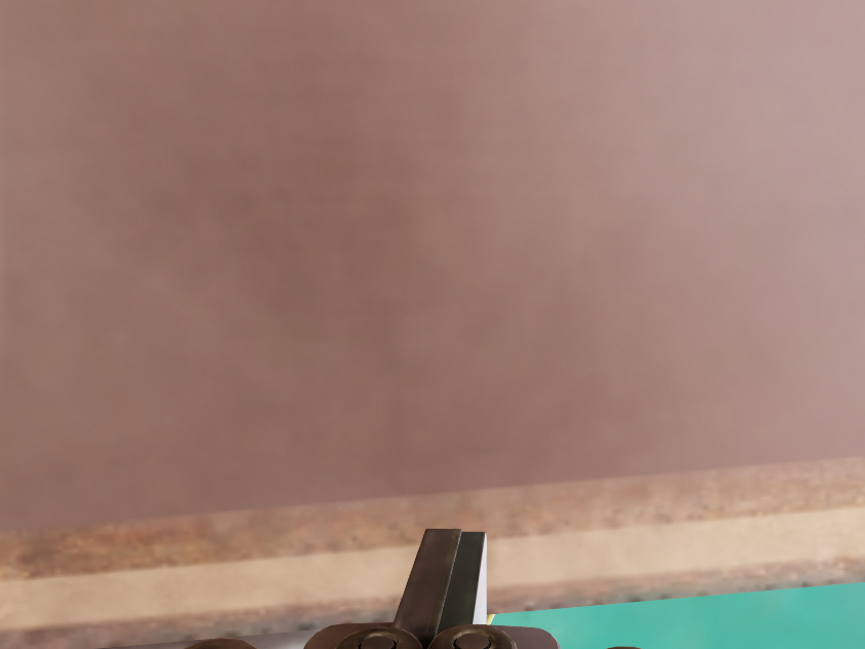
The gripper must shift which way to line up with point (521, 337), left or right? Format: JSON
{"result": "right"}
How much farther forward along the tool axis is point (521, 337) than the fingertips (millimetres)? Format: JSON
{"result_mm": 33}
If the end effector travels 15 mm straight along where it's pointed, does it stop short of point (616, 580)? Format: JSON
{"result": true}
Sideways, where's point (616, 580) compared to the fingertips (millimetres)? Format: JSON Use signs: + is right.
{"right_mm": 32}
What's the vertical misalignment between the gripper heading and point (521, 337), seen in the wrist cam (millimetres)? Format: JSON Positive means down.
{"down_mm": -39}
